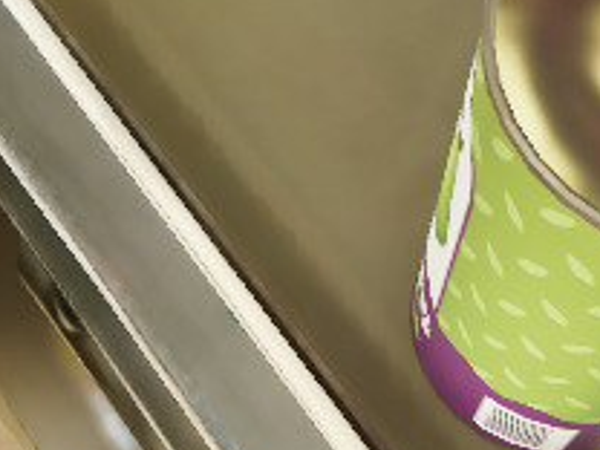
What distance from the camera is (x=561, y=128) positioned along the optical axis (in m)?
0.135

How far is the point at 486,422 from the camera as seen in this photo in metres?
0.209

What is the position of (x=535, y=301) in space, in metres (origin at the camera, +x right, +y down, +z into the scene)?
(0.032, 0.011, 0.156)

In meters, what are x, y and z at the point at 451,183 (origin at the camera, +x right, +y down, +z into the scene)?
(0.022, -0.006, 0.169)

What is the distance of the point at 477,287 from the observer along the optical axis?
17.0 cm

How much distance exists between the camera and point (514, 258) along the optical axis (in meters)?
0.152

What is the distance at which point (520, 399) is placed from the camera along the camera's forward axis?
19.0 centimetres

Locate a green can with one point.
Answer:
[587,214]

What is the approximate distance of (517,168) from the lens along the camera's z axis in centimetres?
13.7

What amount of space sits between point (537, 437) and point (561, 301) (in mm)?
61

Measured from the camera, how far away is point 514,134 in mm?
132

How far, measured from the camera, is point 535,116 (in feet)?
0.444
